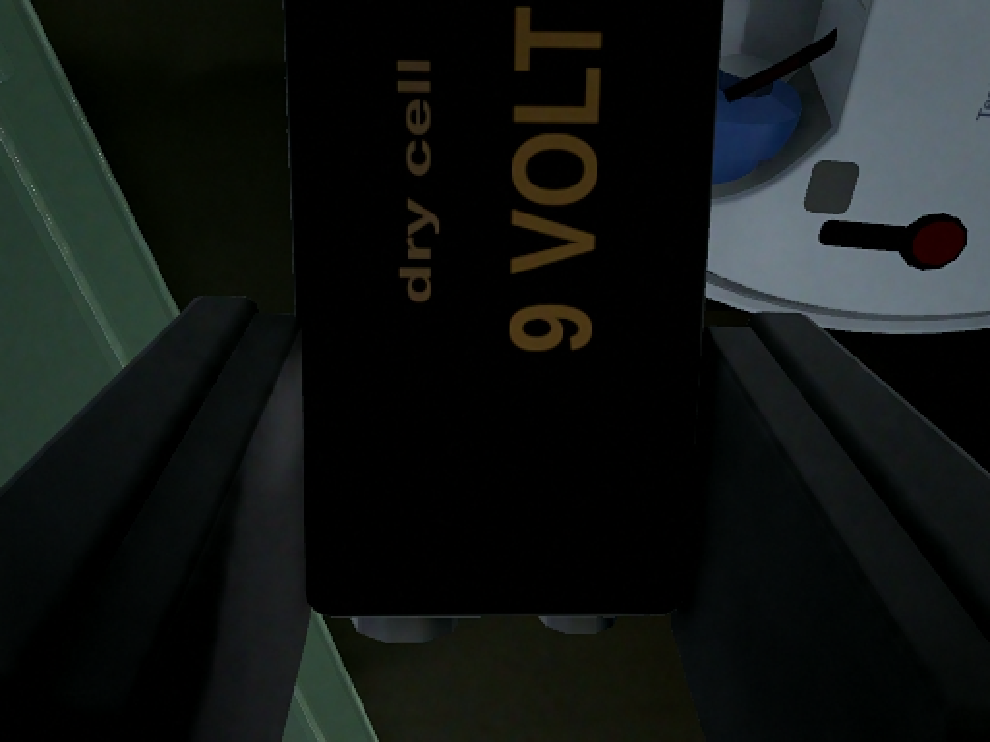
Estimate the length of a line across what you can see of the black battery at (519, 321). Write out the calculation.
Actual size ≈ 2.5 cm
Edge pixels: (300, 321), (703, 321)
Size in pixels = 703 − 300 = 403 px
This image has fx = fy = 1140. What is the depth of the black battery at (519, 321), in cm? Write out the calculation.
Depth = focal length × actual size / size in pixels = 1140 × 2.5 / 403 = 7.1 cm
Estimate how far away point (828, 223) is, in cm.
11.5
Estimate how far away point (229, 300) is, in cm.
7.1
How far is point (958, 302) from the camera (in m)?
0.120
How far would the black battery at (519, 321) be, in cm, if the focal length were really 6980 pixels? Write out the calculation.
Depth = focal length × actual size / size in pixels = 6980 × 2.5 / 403 = 43.3 cm
